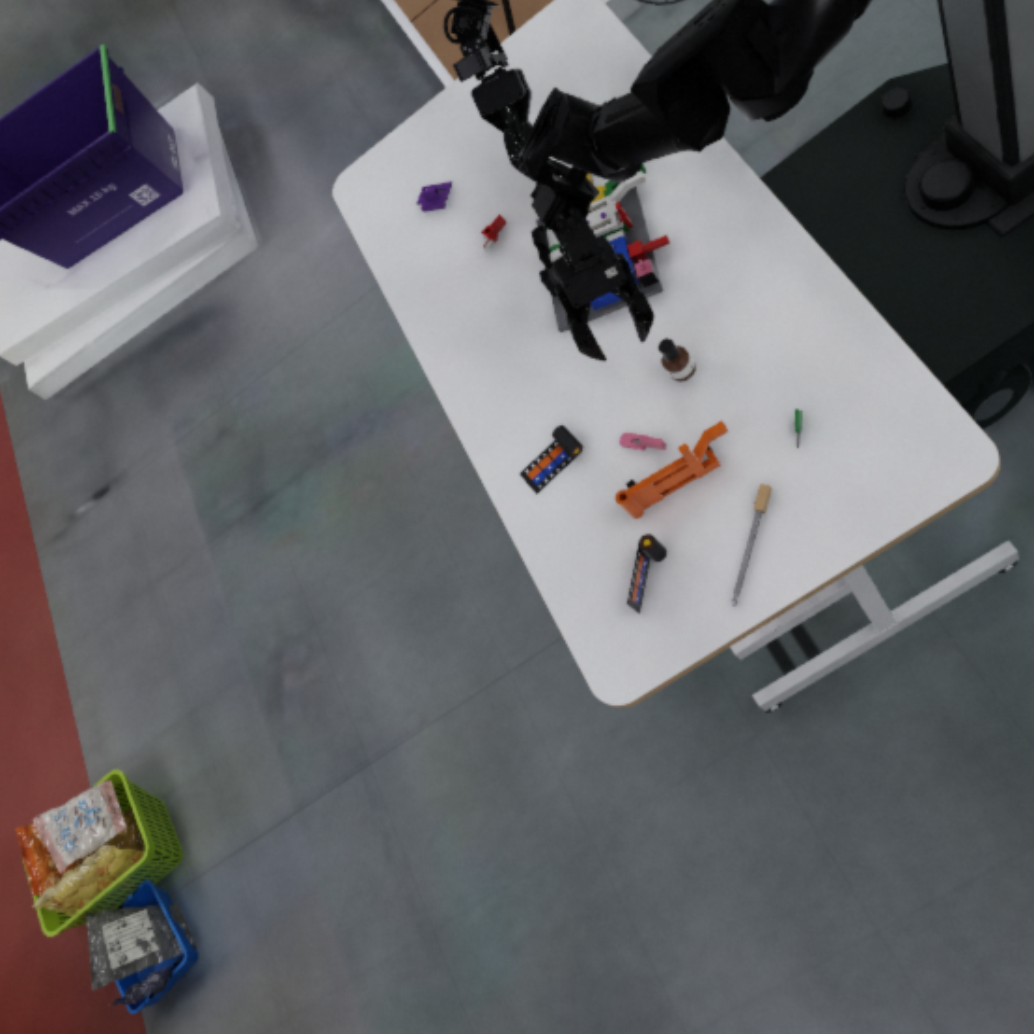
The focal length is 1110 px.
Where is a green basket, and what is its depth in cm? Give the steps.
Location: (94, 876)
Edges: (65, 803), (124, 901)
Size in pixels = √((124 - 65)² + (901 - 803)²) = 114 px
Actual size ≈ 28.1 cm
Depth = focal length × actual size / size in pixels = 1110 × 28.1 / 114 = 273.6 cm
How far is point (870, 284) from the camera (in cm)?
203.1
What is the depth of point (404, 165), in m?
2.060
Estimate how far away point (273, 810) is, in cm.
263.6
